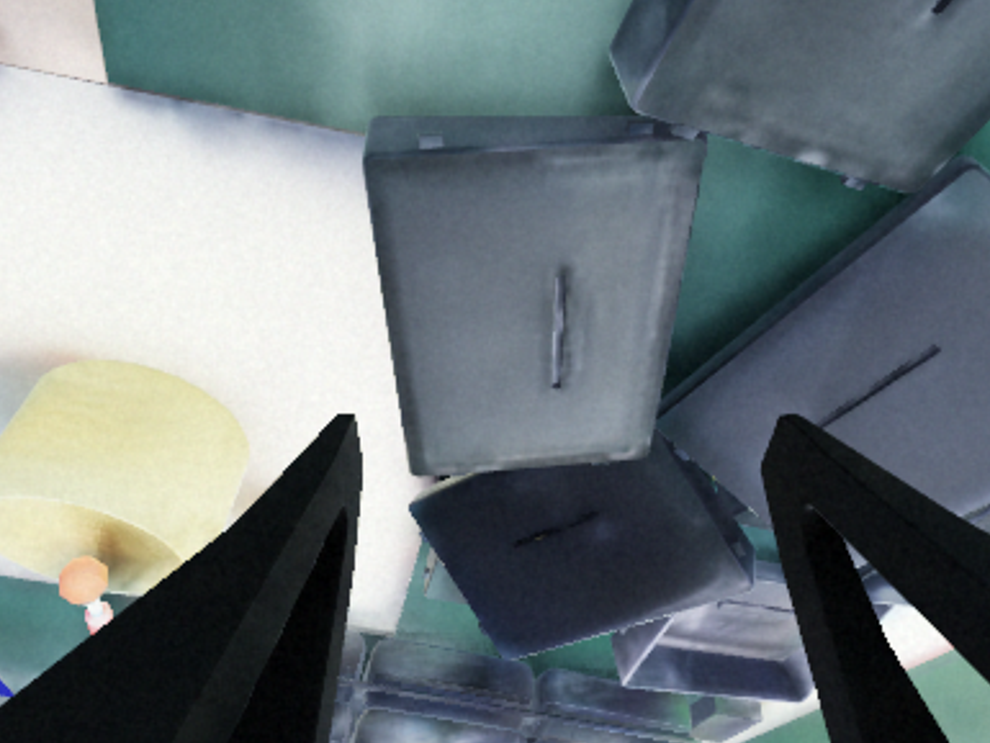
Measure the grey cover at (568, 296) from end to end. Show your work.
True size ≈ 5.6 cm
Edge pixels: (381, 296), (678, 296)
Size in pixels = 678 - 381 = 297 px
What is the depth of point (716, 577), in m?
0.164
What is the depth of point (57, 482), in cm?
14.9
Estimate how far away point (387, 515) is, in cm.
22.0
